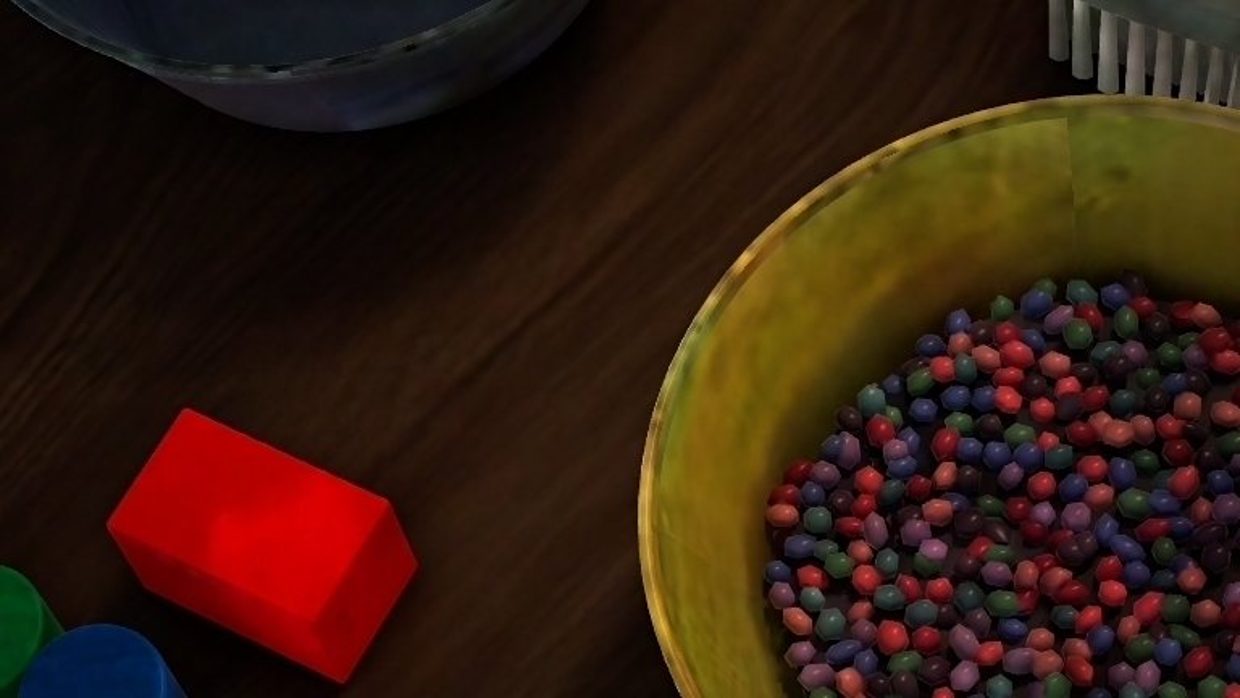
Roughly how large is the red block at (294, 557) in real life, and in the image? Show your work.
True size ≈ 6.0 cm
Opposite edges: (135, 480), (392, 605)
Apparent size = sqrt((392 - 135)^2 + (605 - 480)^2) = 286 px
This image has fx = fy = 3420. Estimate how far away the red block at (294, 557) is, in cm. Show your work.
Depth = focal length * true size / apparent size = 3420 * 6.0 / 286 = 71.7 cm
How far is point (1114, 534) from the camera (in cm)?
67.3
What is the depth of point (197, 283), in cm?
77.1
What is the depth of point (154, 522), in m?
0.707
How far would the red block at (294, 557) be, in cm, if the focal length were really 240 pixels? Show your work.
Depth = focal length * true size / apparent size = 240 * 6.0 / 286 = 5.0 cm
